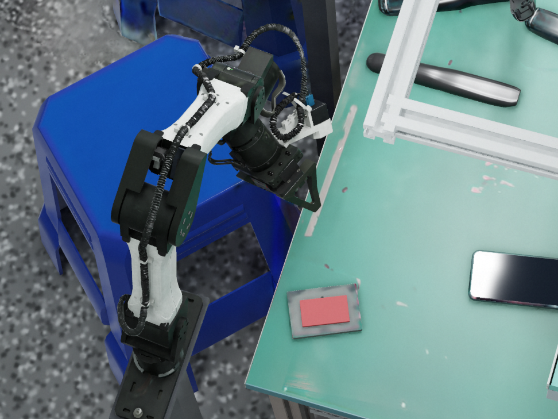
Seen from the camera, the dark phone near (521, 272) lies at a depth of 294 centimetres.
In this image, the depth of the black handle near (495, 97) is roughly 304 centimetres.
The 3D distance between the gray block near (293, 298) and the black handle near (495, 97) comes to 43 centimetres.
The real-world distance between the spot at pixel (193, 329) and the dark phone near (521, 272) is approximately 48 centimetres.
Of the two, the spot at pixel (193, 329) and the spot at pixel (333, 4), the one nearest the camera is the spot at pixel (193, 329).
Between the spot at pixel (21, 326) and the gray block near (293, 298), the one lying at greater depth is the spot at pixel (21, 326).
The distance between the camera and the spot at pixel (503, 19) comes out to 310 centimetres.
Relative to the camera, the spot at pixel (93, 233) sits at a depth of 336 centimetres.
